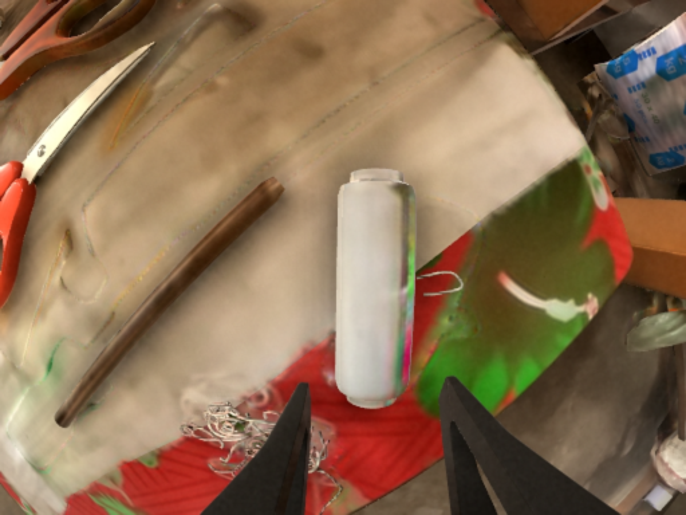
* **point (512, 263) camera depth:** 4.9 in
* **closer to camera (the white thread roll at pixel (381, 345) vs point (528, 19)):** The white thread roll at pixel (381, 345)
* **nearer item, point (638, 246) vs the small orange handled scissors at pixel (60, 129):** The small orange handled scissors at pixel (60, 129)
